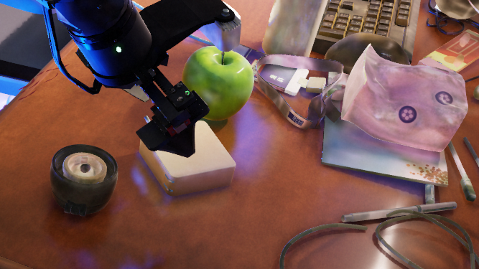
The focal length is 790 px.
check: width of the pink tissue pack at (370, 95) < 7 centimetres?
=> No.
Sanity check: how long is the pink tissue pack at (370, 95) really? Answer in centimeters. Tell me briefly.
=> Around 14.6 centimetres, longest side.
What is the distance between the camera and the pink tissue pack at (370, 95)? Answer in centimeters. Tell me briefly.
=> Depth: 89.0 centimetres.
